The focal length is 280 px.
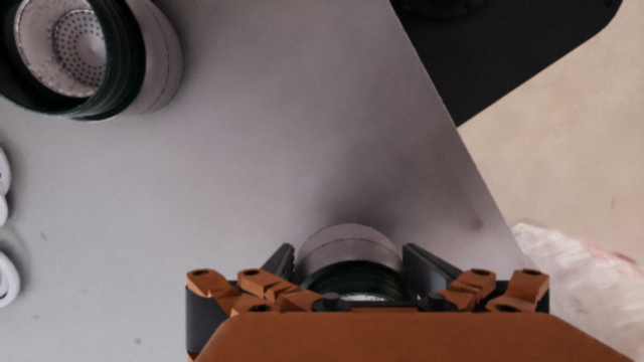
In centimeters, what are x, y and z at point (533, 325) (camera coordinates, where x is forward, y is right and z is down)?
(5.9, 4.4, 3.0)

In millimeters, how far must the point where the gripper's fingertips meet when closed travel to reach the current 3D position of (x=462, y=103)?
377

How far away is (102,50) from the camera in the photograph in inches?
5.50

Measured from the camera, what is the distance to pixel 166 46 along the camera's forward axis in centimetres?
14.5

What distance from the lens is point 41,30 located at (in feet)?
0.43

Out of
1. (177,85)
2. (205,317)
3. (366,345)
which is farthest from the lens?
(177,85)

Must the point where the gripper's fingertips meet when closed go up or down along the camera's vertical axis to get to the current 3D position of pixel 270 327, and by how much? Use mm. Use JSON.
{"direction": "up", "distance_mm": 20}

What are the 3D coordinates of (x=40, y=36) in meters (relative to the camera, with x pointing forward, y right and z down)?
(0.133, -0.132, -0.068)

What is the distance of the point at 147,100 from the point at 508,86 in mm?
495

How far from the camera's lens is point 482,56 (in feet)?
1.41

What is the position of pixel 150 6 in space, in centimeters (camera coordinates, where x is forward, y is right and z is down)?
(14.6, -8.8, -9.0)

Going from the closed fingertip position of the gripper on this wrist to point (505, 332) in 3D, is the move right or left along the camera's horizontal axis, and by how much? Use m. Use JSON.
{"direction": "right", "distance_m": 0.020}

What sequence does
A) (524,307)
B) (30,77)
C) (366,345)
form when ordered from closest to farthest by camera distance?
1. (366,345)
2. (524,307)
3. (30,77)

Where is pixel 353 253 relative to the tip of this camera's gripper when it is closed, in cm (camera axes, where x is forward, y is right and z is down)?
(-4.7, -0.1, -1.4)

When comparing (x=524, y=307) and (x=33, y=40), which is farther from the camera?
(x=33, y=40)

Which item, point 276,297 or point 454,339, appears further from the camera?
point 276,297

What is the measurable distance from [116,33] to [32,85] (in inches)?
2.17

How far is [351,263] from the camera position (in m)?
0.14

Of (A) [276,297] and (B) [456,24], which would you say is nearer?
(A) [276,297]

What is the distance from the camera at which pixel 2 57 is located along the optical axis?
124 mm

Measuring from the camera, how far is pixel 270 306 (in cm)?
7.8

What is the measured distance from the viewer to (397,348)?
0.167 feet

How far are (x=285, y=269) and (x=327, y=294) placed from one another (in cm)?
6.0

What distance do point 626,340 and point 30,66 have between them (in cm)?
102.2

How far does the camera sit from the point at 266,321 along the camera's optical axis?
2.39 inches

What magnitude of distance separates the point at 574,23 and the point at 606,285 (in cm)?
71.3

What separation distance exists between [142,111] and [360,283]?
14.3 centimetres
